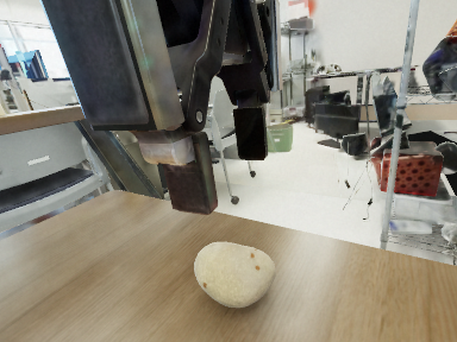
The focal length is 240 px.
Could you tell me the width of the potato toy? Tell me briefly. Probably around 5.0 centimetres.
